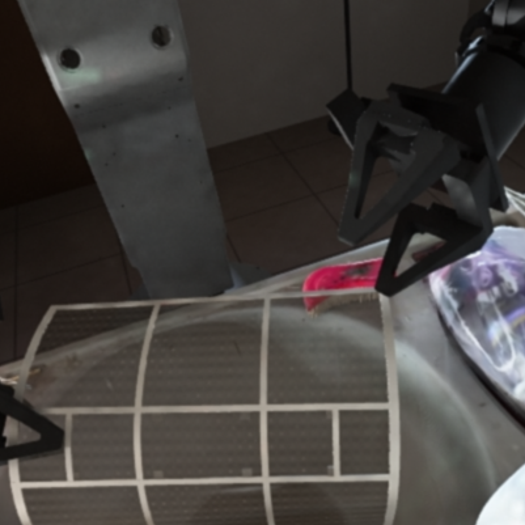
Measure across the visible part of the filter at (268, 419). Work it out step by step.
True span ~ 25.0 cm
Endpoints: (64, 431), (399, 412)
Span in pixels = sqrt((399 - 64)**2 + (431 - 412)**2) = 336 px
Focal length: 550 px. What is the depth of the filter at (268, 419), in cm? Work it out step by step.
Distance from the camera = focal length * true span / span in pixels = 550 * 25.0 / 336 = 40.9 cm
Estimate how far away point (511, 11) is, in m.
0.365
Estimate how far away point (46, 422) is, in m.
0.407
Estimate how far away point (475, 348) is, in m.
0.516
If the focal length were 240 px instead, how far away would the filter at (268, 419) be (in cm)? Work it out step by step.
Distance from the camera = focal length * true span / span in pixels = 240 * 25.0 / 336 = 17.9 cm
